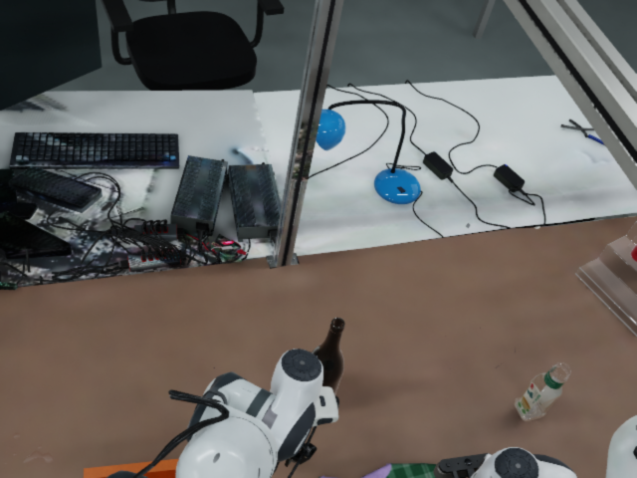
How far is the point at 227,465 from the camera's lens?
819mm

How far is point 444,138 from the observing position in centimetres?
233.6

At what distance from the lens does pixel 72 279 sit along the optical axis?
1754 mm

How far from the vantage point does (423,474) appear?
1.560m

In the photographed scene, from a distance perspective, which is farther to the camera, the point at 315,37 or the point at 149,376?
the point at 149,376

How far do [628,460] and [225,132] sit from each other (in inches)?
59.20

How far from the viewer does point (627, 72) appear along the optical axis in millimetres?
576

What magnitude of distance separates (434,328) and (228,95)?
3.373ft

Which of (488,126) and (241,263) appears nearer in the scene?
(241,263)

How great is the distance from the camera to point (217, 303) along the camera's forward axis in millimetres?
1774

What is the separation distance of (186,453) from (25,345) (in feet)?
3.089

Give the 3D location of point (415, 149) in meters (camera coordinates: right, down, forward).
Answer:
(0.312, -0.286, 2.279)

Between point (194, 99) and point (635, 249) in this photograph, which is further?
point (194, 99)

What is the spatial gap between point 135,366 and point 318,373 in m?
0.625

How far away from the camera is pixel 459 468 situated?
53.51 inches

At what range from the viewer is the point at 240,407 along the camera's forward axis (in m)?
1.144

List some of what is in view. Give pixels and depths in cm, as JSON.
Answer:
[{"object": "electronics", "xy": [228, 243], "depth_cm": 187.6}, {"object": "power supply", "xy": [247, 179], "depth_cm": 199.8}, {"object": "blue lamp", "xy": [408, 190], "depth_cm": 211.5}, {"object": "keyboard", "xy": [103, 147], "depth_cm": 203.3}]

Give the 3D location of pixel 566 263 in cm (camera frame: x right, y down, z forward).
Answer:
(71.3, 7.0, 203.9)
